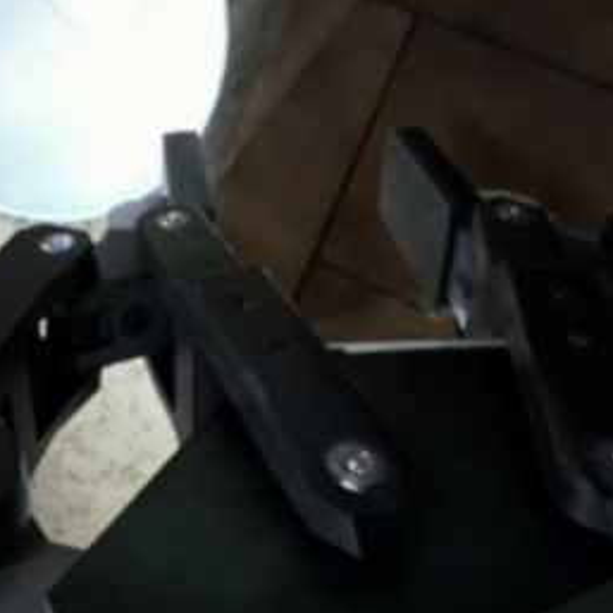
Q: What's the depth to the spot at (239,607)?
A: Approx. 75 mm.
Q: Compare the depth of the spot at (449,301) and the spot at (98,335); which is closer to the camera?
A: The spot at (98,335).
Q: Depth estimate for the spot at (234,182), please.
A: Approx. 508 mm.
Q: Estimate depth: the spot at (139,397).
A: Approx. 341 mm.
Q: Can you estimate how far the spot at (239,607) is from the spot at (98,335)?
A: Approx. 58 mm.
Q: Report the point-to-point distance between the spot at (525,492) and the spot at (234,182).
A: Approx. 438 mm.
